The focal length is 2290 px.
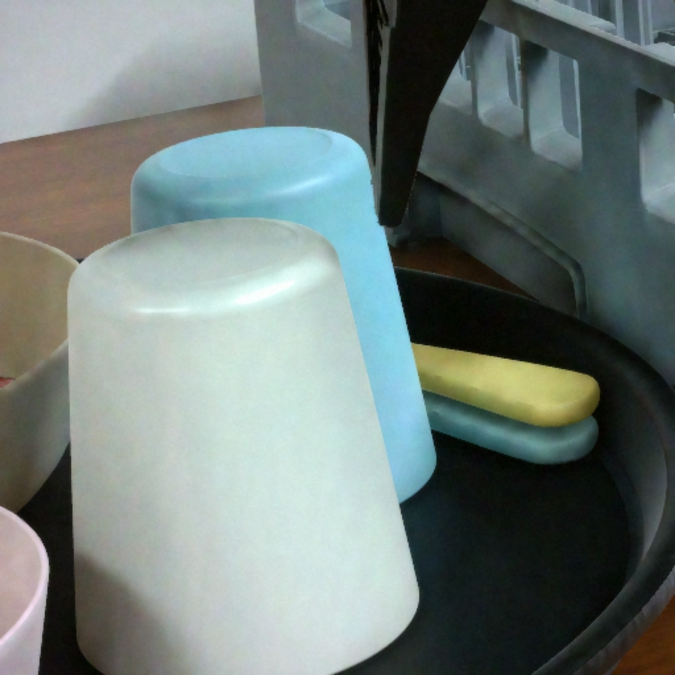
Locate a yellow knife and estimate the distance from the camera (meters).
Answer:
[522,401], 0.574 meters

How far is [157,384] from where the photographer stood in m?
0.460

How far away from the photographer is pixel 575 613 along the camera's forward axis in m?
0.494

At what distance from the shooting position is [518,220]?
649mm

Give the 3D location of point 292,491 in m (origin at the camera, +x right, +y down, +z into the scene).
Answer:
(-0.009, 0.031, 0.467)

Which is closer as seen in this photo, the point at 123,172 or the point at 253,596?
the point at 253,596

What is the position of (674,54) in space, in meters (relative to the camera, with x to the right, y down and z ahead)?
(0.081, -0.068, 0.547)

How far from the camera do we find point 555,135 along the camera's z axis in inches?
24.95

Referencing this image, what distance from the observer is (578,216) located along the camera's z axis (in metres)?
0.609

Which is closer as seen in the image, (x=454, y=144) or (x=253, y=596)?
(x=253, y=596)

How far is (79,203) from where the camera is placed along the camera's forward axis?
0.856 m

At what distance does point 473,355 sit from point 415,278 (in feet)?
0.186

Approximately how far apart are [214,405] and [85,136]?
50.8 centimetres

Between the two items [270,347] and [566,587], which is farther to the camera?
[566,587]

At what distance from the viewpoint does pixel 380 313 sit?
549 mm

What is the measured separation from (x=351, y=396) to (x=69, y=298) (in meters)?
0.062

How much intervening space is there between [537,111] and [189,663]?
222 millimetres

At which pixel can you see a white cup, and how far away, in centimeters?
(186, 495), 46.5 centimeters

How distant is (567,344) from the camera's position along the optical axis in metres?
0.603
